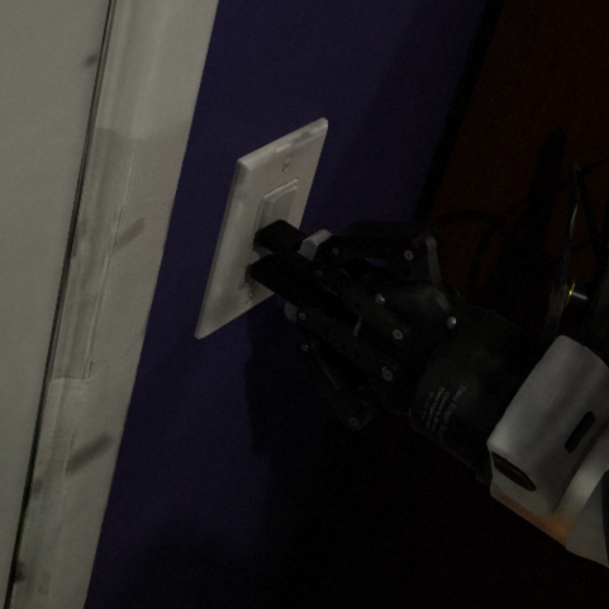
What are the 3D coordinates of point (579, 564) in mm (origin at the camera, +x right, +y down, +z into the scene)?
(194, 183, 989)

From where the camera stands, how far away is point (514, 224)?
86.6 cm

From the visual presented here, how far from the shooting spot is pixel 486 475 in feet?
2.334

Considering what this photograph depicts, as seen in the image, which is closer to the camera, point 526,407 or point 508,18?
point 526,407

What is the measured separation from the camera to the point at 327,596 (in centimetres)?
116.1

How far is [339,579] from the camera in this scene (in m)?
1.143

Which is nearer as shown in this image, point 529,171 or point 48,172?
point 48,172

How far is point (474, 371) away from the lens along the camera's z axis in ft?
2.271

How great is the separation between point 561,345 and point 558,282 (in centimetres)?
4.9

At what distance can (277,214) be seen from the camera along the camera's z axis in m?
0.782

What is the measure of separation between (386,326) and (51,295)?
0.590ft

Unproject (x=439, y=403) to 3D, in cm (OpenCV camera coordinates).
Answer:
(6.8, 5.0, 69.9)

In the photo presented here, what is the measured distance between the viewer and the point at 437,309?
711mm

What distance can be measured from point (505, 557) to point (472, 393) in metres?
0.371

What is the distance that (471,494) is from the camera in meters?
1.023

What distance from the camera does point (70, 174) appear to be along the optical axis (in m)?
0.608

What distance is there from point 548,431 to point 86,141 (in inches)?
9.64

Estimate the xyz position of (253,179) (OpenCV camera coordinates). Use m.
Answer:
(-0.027, -0.067, 0.739)

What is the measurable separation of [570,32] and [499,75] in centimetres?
5.8

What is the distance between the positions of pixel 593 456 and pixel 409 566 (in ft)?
1.487
